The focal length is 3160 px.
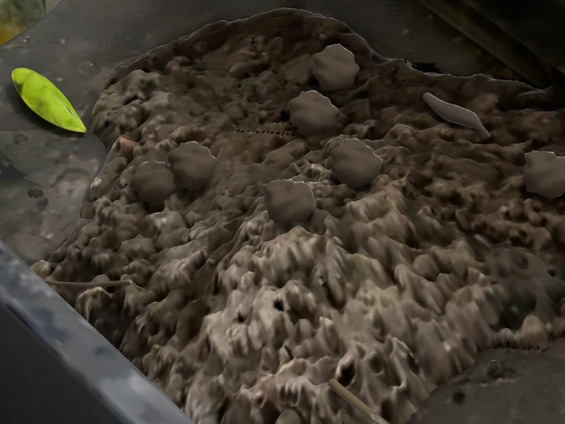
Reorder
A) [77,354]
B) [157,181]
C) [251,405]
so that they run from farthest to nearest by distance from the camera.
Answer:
[157,181], [251,405], [77,354]

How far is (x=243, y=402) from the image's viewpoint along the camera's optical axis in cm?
144.2

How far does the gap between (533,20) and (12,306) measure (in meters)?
0.43

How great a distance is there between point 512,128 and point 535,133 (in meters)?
0.01

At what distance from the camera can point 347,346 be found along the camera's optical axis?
1.45 m

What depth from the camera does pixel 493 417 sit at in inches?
56.70

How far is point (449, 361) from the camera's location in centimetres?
145.8

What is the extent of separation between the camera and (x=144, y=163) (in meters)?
1.55

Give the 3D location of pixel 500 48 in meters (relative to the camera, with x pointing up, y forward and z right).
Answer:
(0.083, 1.603, 0.111)

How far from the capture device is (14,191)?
5.215 ft

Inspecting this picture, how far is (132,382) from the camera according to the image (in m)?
1.22

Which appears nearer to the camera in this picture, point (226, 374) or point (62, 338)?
point (62, 338)

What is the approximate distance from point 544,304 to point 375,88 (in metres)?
0.17

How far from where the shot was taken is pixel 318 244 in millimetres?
1463

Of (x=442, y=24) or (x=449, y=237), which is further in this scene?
(x=442, y=24)

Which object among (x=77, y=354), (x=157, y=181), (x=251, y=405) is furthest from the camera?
(x=157, y=181)

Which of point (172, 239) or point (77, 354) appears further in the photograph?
point (172, 239)

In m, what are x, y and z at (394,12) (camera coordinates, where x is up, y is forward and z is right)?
(0.104, 1.640, 0.058)

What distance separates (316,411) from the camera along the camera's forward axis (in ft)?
4.71

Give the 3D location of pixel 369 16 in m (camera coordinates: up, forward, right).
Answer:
(0.102, 1.641, 0.045)

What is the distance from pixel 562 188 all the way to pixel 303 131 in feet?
0.46

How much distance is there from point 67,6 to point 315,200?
0.847 feet

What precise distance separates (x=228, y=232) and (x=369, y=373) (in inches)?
4.33
